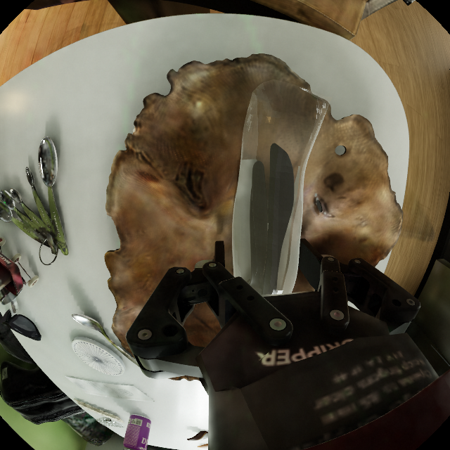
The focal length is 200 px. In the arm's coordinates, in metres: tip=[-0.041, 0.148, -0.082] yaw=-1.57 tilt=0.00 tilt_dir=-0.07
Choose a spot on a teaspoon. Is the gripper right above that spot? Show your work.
Teaspoon: at (79, 318)
Where the gripper would land: (258, 245)
Gap right in the picture ~ -0.226 m
Gap up in the picture ~ -0.112 m
Picture right, in the arm's axes = (cos(yaw), sin(yaw)) = (cos(-1.57), sin(-1.57)) = (0.001, -1.000)
Picture up, in the arm's axes = (-sin(yaw), cos(yaw)) = (1.000, 0.001)
Move = gap right * picture right + gap up * picture up = -0.226 * (0.001, -1.000) + (-0.112) * (1.000, 0.001) = (-0.112, 0.226) m
New position = tip + move = (-0.041, 0.148) + (-0.112, 0.226) = (-0.153, 0.374) m
Length of the move = sqrt((-0.112)**2 + 0.226**2) = 0.252 m
Lined up (within 0.02 m)? 0.252 >= 0.02, so no
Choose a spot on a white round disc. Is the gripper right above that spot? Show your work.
White round disc: at (114, 363)
Where the gripper would land: (258, 245)
Gap right in the picture ~ -0.211 m
Gap up in the picture ~ -0.220 m
Picture right, in the arm's axes = (cos(yaw), sin(yaw)) = (cos(-1.57), sin(-1.57)) = (0.001, -1.000)
Picture up, in the arm's axes = (-sin(yaw), cos(yaw)) = (1.000, 0.001)
Move = gap right * picture right + gap up * picture up = -0.211 * (0.001, -1.000) + (-0.220) * (1.000, 0.001) = (-0.220, 0.211) m
New position = tip + move = (-0.041, 0.148) + (-0.220, 0.211) = (-0.261, 0.359) m
Length of the move = sqrt((-0.220)**2 + 0.211**2) = 0.305 m
Lined up (within 0.02 m)? 0.305 >= 0.02, so no
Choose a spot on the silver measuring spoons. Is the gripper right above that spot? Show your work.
Silver measuring spoons: at (40, 234)
Where the gripper would land: (258, 245)
Gap right in the picture ~ -0.250 m
Gap up in the picture ~ 0.007 m
Picture right, in the arm's axes = (cos(yaw), sin(yaw)) = (cos(-1.57), sin(-1.57)) = (0.001, -1.000)
Picture up, in the arm's axes = (-sin(yaw), cos(yaw)) = (1.000, 0.001)
Move = gap right * picture right + gap up * picture up = -0.250 * (0.001, -1.000) + 0.007 * (1.000, 0.001) = (0.007, 0.250) m
New position = tip + move = (-0.041, 0.148) + (0.007, 0.250) = (-0.034, 0.398) m
Length of the move = sqrt(0.007**2 + 0.250**2) = 0.250 m
Lined up (within 0.02 m)? 0.250 >= 0.02, so no
